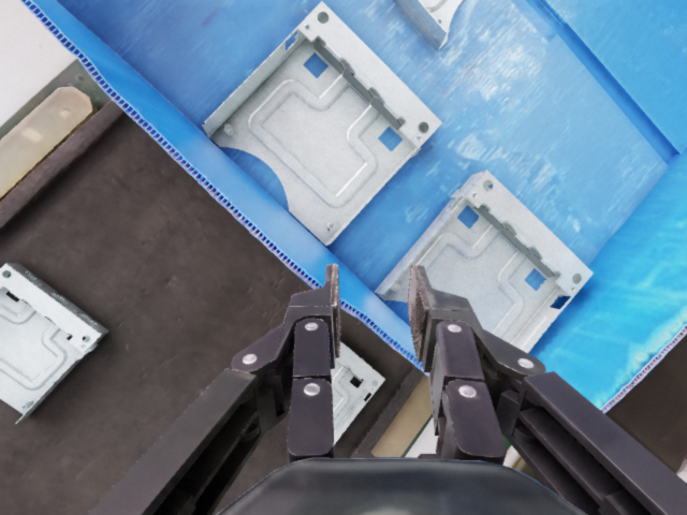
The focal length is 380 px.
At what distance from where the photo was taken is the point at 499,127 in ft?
0.960

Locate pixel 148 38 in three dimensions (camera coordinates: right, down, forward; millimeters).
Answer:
(-134, -151, 262)

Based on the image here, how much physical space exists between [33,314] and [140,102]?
13.08 inches

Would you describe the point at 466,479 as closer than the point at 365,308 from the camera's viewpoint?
Yes

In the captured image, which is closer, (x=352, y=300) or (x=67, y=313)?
(x=352, y=300)

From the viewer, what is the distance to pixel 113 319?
0.421 metres

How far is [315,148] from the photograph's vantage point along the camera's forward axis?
275mm

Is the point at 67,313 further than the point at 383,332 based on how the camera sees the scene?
Yes

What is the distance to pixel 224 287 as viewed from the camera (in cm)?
45.2

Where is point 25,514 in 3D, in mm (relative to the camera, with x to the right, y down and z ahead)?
(-332, 268, 399)

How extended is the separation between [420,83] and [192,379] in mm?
391

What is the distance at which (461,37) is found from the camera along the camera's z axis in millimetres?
286

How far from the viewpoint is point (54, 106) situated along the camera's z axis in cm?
41.4

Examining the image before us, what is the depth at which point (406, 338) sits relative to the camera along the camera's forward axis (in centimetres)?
22.9

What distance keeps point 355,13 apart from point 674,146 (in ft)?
0.908

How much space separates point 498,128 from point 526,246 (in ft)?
0.307

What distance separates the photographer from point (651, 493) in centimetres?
7.0
